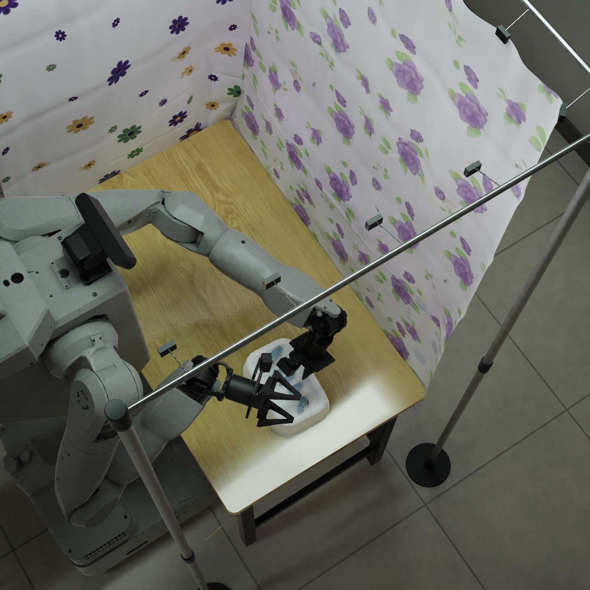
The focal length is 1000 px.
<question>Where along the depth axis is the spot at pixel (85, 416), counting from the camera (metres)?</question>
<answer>around 2.00 m</answer>
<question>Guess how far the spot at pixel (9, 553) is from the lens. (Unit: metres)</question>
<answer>around 3.22 m</answer>
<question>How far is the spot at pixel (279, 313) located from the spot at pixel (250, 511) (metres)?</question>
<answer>around 0.70 m</answer>
